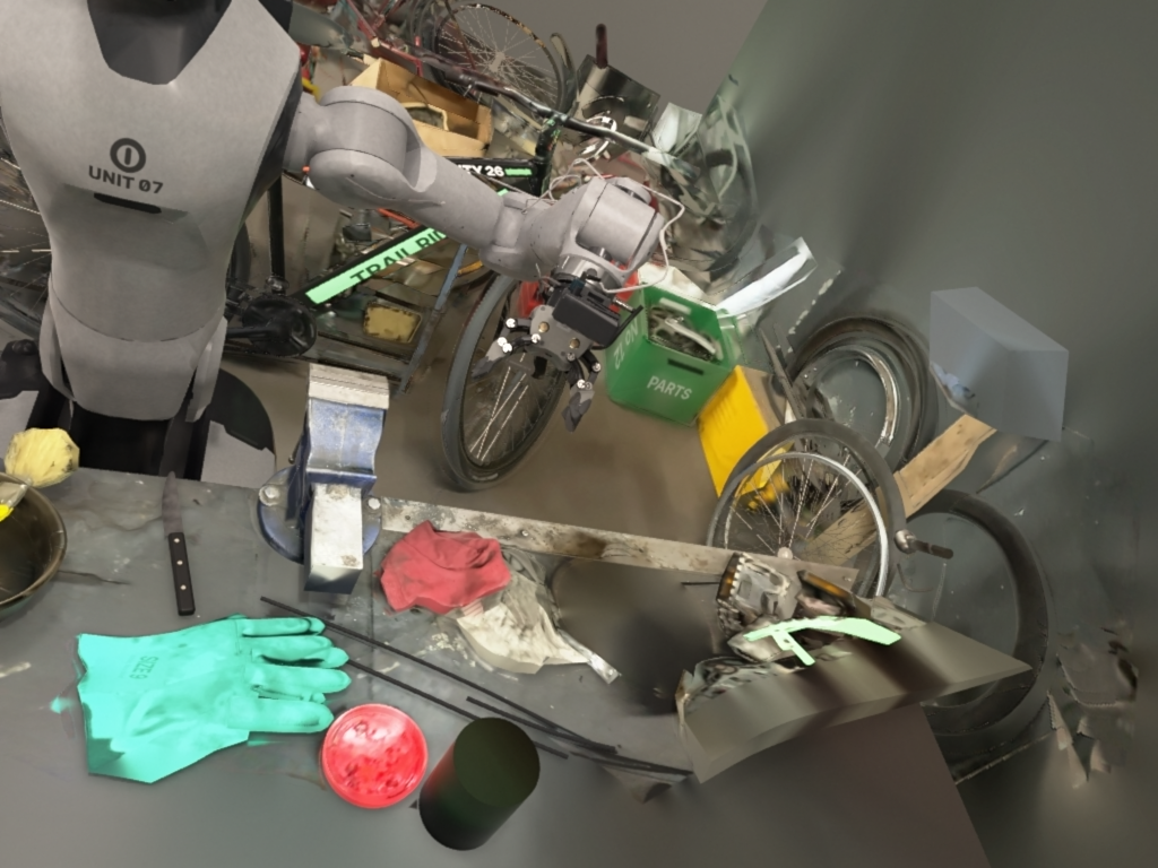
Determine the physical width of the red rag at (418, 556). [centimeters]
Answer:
14.6 centimeters
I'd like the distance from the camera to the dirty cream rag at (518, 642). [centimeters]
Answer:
Approximately 107.6 centimeters.
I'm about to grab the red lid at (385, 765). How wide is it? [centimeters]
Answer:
10.9 centimeters, roughly.
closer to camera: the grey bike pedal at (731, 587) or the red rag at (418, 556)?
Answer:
The red rag is the nearer one.
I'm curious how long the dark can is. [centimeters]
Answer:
About 14.0 centimeters.
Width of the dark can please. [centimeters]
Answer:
Maybe 8.7 centimeters.
